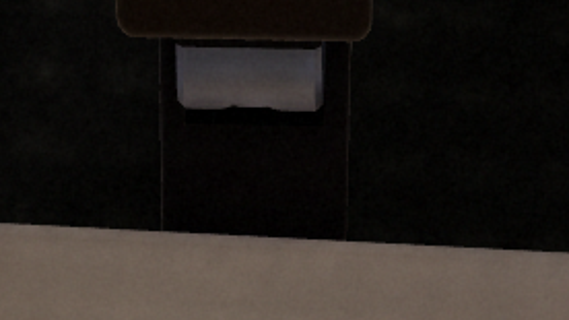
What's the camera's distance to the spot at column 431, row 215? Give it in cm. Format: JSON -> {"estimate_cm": 115.6}
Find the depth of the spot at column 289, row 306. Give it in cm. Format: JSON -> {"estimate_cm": 41.0}
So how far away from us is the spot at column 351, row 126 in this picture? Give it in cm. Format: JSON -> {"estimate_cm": 116.6}
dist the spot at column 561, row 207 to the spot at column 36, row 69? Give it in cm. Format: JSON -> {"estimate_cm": 17.4}
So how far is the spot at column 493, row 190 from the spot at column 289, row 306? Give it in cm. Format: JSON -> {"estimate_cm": 75.1}
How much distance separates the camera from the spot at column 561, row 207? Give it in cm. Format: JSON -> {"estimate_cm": 115.6}
